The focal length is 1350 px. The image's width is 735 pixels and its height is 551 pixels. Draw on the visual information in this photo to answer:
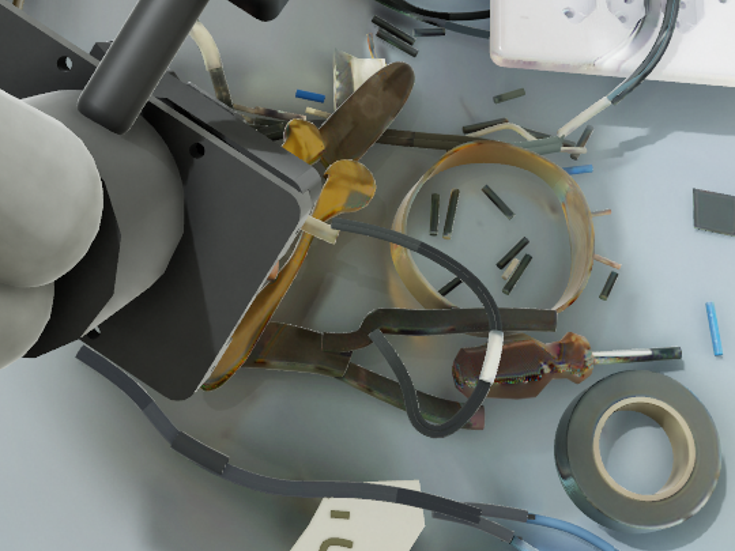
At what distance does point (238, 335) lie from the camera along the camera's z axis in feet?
1.742

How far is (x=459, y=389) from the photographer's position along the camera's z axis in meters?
0.548

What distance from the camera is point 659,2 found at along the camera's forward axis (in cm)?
58.1

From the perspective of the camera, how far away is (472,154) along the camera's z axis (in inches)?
22.83

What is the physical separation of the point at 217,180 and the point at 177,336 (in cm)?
4.3

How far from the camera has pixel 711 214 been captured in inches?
23.52

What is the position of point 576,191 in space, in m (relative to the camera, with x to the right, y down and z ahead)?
(0.088, -0.036, 0.572)

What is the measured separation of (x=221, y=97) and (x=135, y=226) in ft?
0.902

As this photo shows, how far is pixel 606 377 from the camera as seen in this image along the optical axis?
1.813 feet

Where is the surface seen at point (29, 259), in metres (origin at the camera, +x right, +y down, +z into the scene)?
(-0.070, -0.003, 0.276)

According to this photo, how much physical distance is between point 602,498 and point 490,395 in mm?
59

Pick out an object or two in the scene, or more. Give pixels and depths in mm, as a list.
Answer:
- black insulating tape roll (688, 495): 544 mm
- yellow handled wire cutters (334, 143): 563 mm
- beige tape roll (517, 157): 580 mm
- dark cable (159, 419): 535 mm
- white triple socket plate (547, 8): 572 mm
- black pliers (302, 346): 545 mm

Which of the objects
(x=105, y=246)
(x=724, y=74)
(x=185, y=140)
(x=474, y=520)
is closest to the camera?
(x=105, y=246)

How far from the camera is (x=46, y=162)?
0.892 feet

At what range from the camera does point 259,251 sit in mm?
337

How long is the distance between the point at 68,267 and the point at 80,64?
6.9 centimetres

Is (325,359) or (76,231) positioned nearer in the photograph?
(76,231)

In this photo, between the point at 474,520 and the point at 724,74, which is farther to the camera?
the point at 724,74
